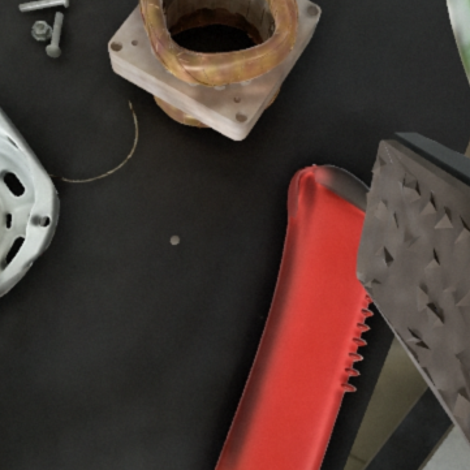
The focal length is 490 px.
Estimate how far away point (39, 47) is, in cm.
22.9
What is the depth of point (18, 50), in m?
0.228
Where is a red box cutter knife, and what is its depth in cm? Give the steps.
Pixel: (262, 431)
Edges: (259, 343), (356, 370)
Size in pixels = √((356 − 259)² + (370 − 343)²) = 101 px
Real size ≈ 3.7 cm
Depth = focal length × real size / size in pixels = 490 × 3.7 / 101 = 18.0 cm
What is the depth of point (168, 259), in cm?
20.3
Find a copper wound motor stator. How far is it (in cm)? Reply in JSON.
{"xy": [229, 82], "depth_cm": 18.7}
